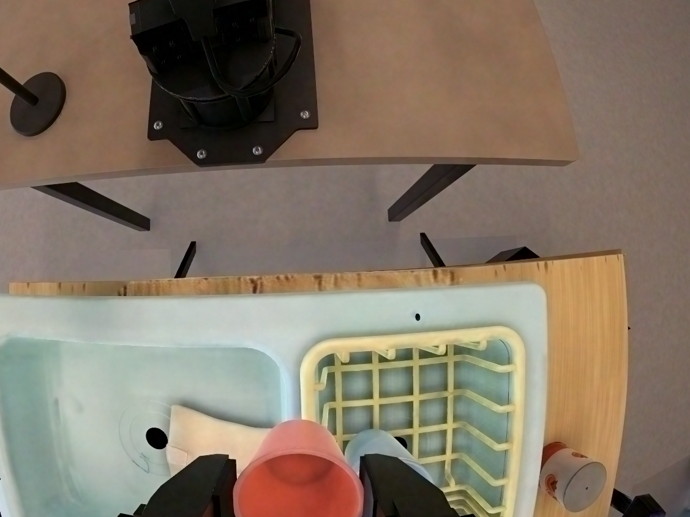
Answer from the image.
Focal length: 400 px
[request] Is the yellow dish rack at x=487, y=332 at a distance of less than 56 millimetres from the tips of the gripper fingers? Yes or no?
[reply] No
